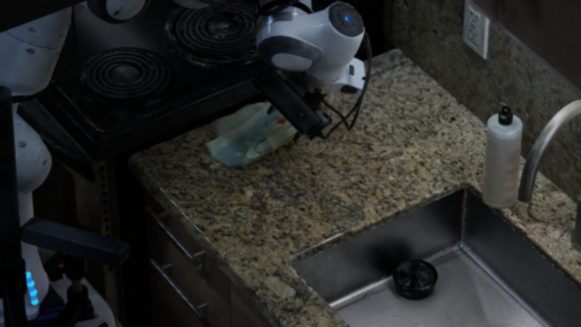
How wide must the gripper open to fit around the black sink stopper?
From the image, the width of the black sink stopper is estimated at 0.08m.
How wide is the white soap bottle at (501, 161), for grasping purposes?
The white soap bottle at (501, 161) is approximately 0.06m in width.
Find the distance between the white soap bottle at (501, 161) and the camera.
Measured from the camera, the white soap bottle at (501, 161) is 4.00m away.
